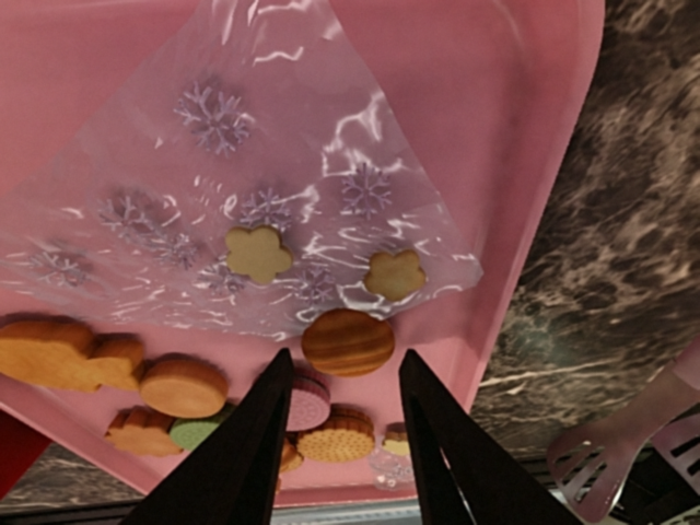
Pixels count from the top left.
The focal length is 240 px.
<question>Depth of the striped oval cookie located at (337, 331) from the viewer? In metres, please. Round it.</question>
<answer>About 0.09 m</answer>
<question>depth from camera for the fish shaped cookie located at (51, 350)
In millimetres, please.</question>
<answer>About 92 mm</answer>
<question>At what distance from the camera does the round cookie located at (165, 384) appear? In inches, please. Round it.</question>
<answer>About 4 in</answer>
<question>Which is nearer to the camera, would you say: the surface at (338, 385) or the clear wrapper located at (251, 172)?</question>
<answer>The clear wrapper located at (251, 172)</answer>
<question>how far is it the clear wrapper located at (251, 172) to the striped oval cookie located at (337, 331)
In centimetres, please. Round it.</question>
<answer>About 6 cm</answer>
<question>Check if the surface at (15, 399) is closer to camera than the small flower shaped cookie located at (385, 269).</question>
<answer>No</answer>
